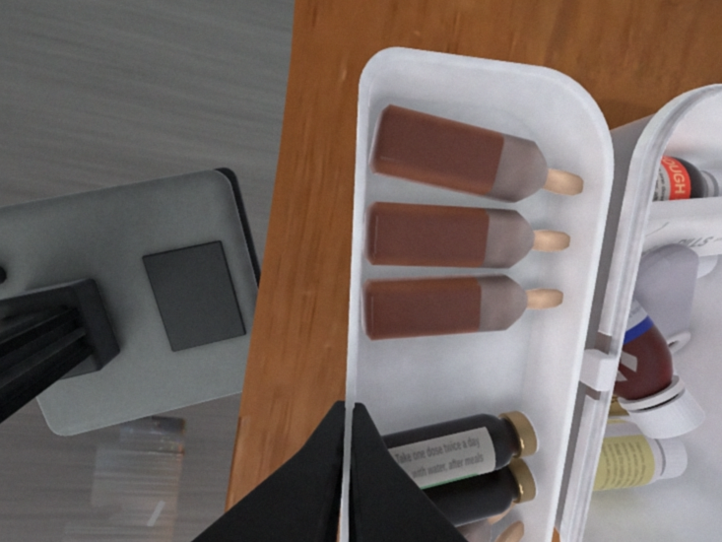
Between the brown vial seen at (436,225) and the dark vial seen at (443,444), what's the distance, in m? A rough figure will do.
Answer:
0.07
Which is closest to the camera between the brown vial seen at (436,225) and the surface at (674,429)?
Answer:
brown vial seen at (436,225)
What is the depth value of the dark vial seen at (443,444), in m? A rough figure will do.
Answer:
0.11
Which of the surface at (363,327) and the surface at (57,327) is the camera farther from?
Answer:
surface at (57,327)
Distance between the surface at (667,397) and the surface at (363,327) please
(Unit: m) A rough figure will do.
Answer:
0.18
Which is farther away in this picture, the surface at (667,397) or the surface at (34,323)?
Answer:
surface at (34,323)
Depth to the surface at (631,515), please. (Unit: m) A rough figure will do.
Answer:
0.21
